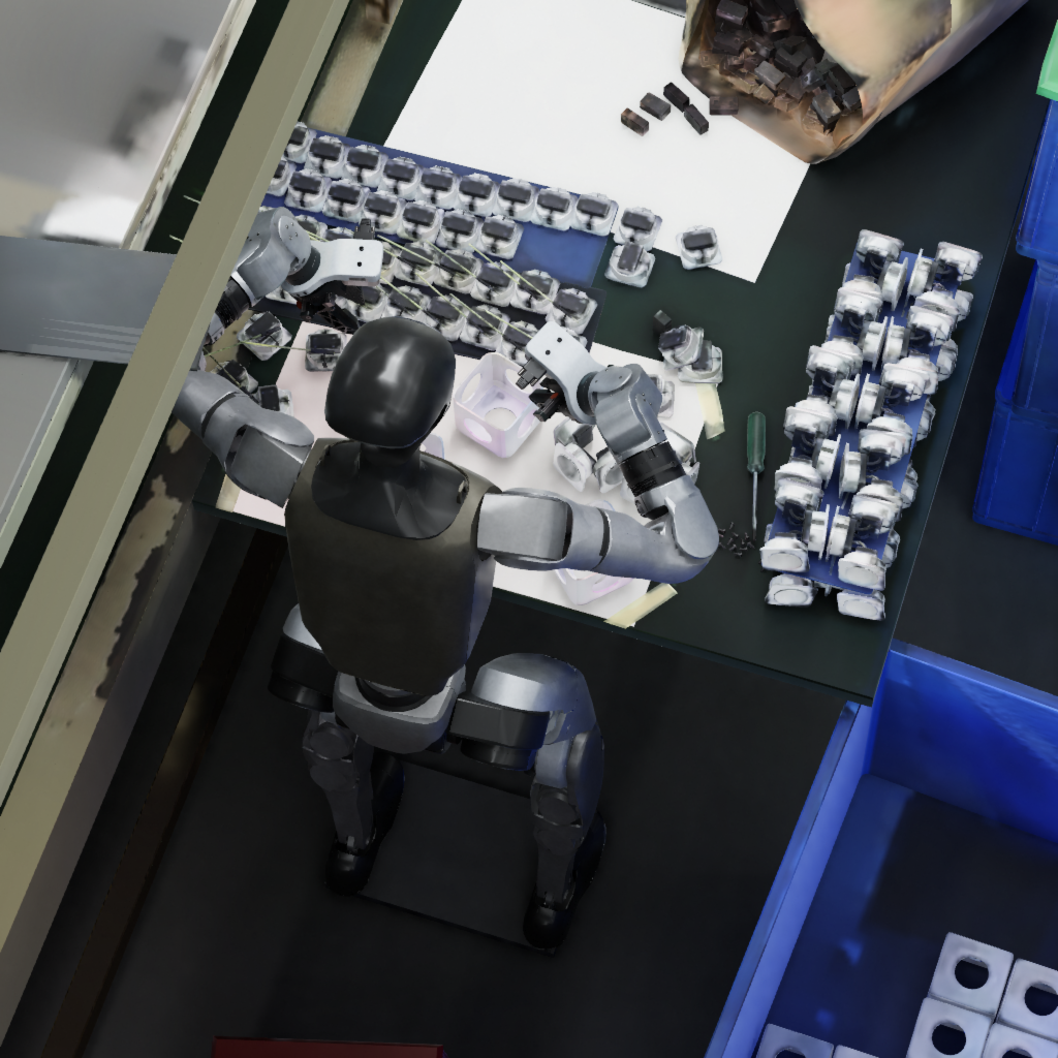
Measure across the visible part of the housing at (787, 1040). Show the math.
Real size ≈ 7.1 cm
Endpoints: (761, 1040), (823, 1040)
Apparent size = 823 - 761 = 62 px
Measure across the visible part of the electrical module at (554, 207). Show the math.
Real size ≈ 5.0 cm
Endpoints: (548, 228), (560, 188)
Apparent size = √((560 - 548)² + (228 - 188)²) = 42 px
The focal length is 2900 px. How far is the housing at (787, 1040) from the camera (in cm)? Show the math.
Depth = focal length · real size / apparent size = 2900 · 7.1 / 62 = 332.1 cm
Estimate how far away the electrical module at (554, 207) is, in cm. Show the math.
Depth = focal length · real size / apparent size = 2900 · 5.0 / 42 = 345.2 cm
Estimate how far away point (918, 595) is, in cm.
404.9
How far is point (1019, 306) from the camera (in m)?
4.257
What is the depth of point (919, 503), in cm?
327.7
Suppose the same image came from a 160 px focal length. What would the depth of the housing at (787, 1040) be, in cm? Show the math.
Depth = focal length · real size / apparent size = 160 · 7.1 / 62 = 18.3 cm
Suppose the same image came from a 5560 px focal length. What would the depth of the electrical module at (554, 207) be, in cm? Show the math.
Depth = focal length · real size / apparent size = 5560 · 5.0 / 42 = 661.9 cm
